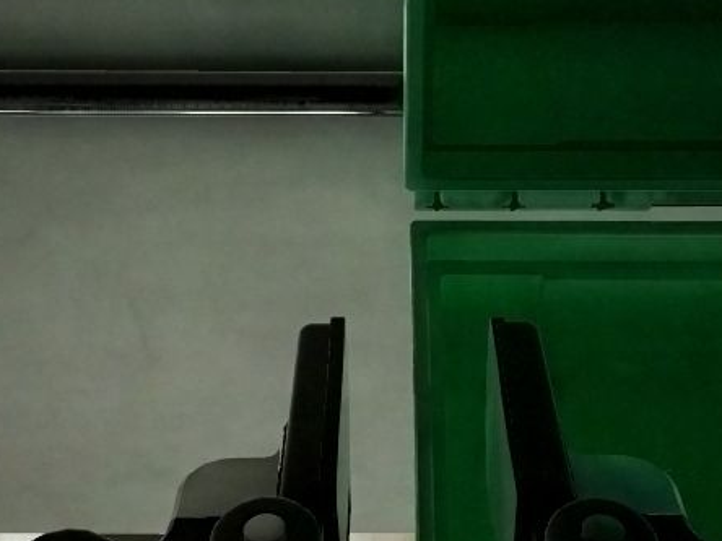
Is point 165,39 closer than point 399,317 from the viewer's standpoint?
Yes

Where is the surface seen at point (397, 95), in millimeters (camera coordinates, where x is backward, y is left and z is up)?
(-208, -8, 37)

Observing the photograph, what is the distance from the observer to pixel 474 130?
0.565ft

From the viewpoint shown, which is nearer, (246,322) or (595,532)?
(595,532)

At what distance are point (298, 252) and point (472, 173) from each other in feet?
0.292

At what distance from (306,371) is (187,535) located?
29 millimetres

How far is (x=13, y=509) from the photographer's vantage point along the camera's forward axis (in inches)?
12.01

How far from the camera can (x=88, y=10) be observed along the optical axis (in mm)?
208

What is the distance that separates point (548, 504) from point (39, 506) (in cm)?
23.4

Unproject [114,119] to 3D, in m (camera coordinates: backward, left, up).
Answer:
(-0.223, 0.056, 0.034)

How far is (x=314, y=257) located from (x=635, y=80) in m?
0.094

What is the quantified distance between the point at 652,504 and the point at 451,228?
0.065m

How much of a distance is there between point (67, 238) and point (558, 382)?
12.8cm

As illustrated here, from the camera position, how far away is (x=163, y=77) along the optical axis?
209 mm

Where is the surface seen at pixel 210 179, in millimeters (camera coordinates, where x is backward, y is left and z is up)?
(-232, 36, 22)

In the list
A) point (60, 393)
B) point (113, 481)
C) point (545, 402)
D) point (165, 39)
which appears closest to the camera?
point (545, 402)

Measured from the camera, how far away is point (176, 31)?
0.690 ft

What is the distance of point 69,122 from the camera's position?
22.3 cm

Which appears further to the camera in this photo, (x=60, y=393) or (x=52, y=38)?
(x=60, y=393)

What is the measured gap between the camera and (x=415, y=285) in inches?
6.26

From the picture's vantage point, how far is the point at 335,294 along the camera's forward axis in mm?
253

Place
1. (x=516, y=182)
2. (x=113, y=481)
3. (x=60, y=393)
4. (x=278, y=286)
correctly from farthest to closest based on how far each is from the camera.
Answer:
1. (x=113, y=481)
2. (x=60, y=393)
3. (x=278, y=286)
4. (x=516, y=182)

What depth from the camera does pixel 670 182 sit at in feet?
0.533
